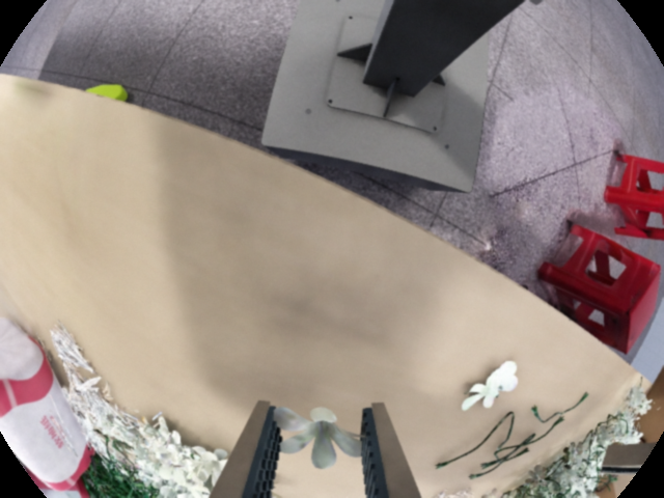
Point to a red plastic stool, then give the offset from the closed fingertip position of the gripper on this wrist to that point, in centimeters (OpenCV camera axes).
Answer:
[615, 197], offset (149.9, -33.2, 68.9)

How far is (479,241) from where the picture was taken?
88.5cm

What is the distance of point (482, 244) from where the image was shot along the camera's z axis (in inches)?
34.97

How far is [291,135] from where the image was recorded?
510 millimetres

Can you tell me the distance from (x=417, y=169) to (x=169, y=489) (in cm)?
63.7

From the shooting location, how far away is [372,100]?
1.596ft

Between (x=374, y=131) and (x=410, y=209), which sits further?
(x=410, y=209)

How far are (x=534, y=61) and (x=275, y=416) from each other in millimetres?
1440

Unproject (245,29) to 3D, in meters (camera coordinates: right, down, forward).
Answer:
(-0.316, -0.801, 0.677)

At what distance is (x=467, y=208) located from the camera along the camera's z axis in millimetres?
855

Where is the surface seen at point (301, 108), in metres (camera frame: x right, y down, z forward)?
(-0.065, -0.298, 0.497)

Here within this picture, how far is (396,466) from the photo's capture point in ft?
0.157

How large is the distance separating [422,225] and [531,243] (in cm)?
54.8

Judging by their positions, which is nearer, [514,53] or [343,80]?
[343,80]

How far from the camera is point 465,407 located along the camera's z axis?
0.373ft

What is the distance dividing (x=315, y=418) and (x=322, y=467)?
2.4cm

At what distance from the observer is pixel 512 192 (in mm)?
843

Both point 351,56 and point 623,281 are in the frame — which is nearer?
point 351,56
